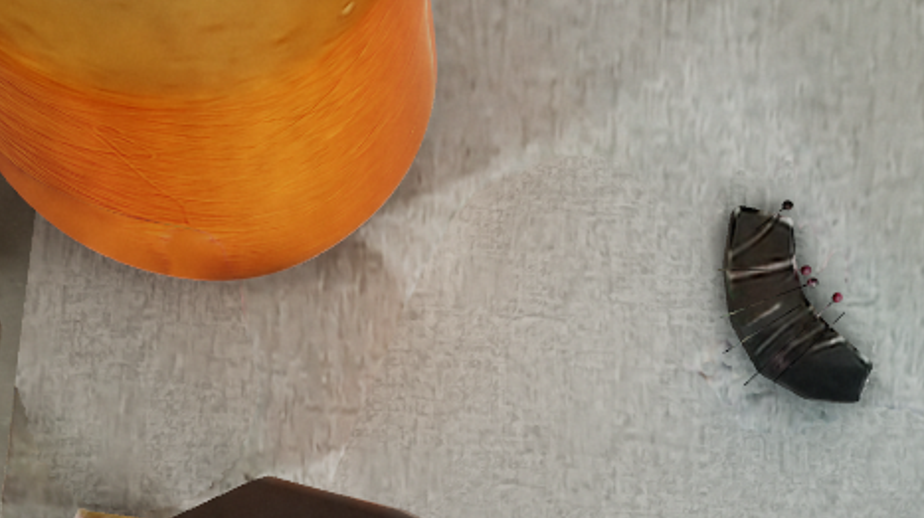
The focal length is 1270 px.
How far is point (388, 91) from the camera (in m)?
0.365
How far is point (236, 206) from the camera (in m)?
0.372
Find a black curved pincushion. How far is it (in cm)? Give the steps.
Position in the image: (756, 295)
Endpoints: (730, 215), (821, 401)
Apparent span = √((821 - 730)² + (401 - 215)²) = 207 px
Actual span ≈ 7.3 cm
Distance from the camera = focal length × actual span / apparent span = 1270 × 7.3 / 207 = 44.8 cm
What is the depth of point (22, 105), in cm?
33.2
